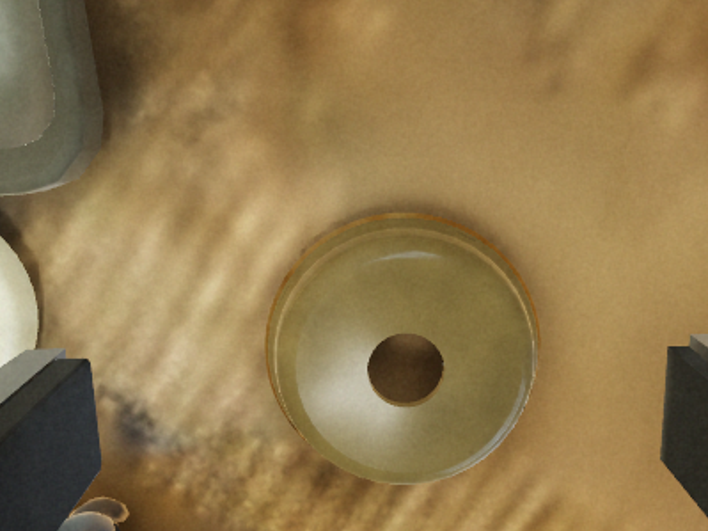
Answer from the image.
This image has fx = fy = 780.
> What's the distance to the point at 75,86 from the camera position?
approximately 110 mm
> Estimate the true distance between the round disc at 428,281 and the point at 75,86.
approximately 57 mm
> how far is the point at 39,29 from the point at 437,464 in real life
approximately 84 mm
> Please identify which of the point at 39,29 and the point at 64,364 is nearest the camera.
the point at 64,364
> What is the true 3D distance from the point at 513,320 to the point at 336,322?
approximately 26 mm
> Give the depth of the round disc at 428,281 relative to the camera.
approximately 111 mm
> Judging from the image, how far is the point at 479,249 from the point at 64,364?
approximately 65 mm
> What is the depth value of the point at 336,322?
approximately 112 mm
